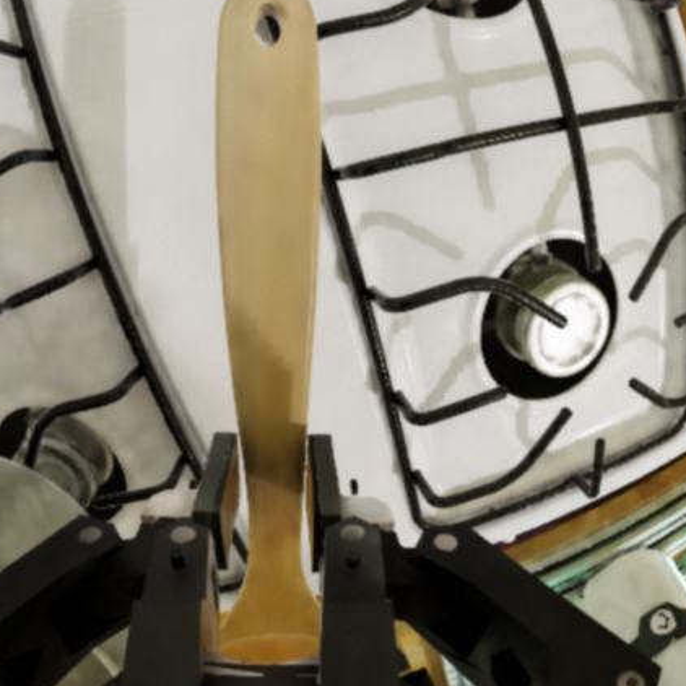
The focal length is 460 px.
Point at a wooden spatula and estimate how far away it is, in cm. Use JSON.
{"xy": [285, 254], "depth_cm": 10.9}
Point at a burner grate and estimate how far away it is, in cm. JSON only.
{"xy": [522, 130], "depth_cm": 16.5}
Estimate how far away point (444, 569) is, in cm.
7.6
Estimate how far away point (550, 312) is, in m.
0.185
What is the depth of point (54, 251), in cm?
22.9
